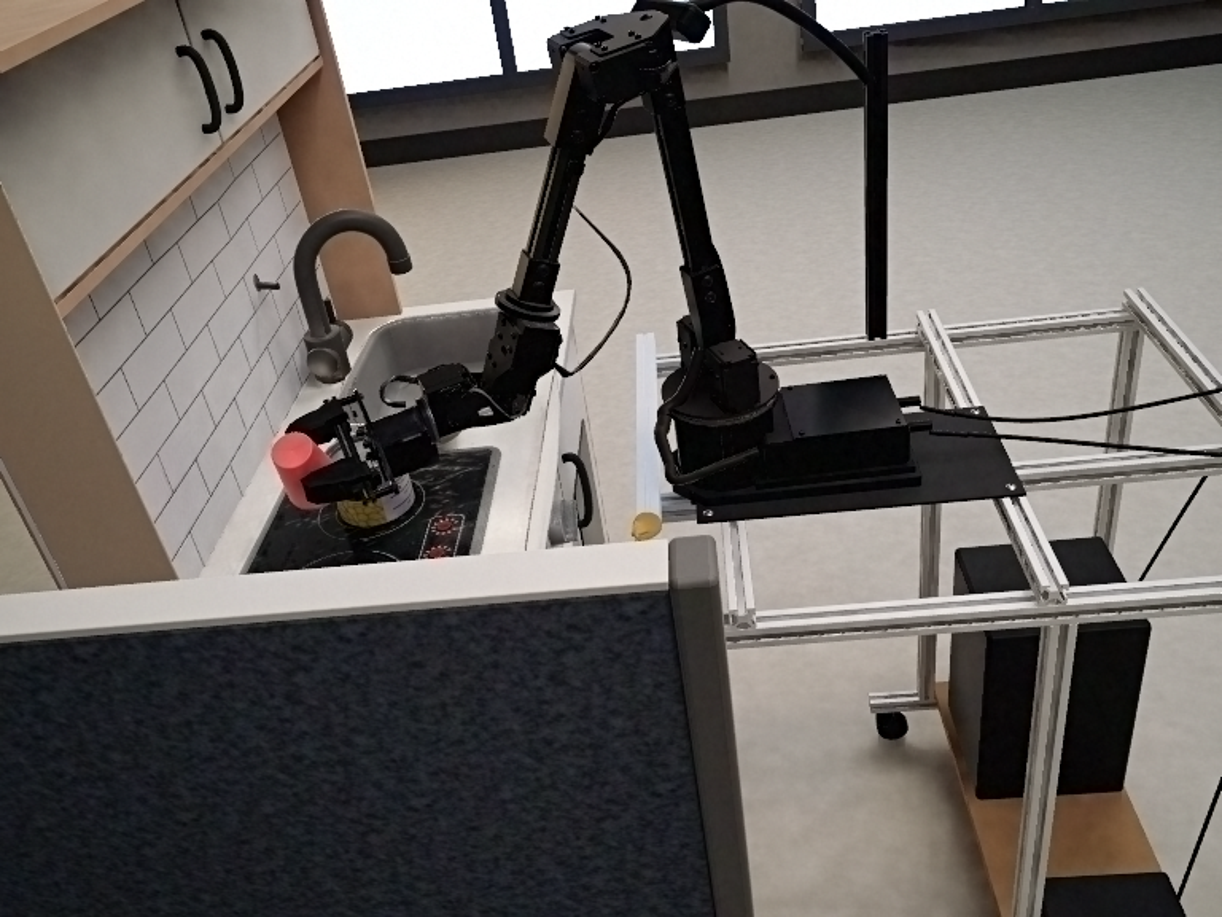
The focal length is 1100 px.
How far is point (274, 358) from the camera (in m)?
1.081
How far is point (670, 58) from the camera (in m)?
0.760
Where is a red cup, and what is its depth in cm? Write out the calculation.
Pixel: (287, 452)
Edge pixels: (281, 481), (330, 459)
Span in the image = sqrt((330 - 281)**2 + (481 - 459)**2) = 54 px
Real span ~ 3.9 cm
Distance from the camera = focal length * real span / span in the image = 1100 * 3.9 / 54 = 79.4 cm
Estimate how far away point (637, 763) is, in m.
0.457
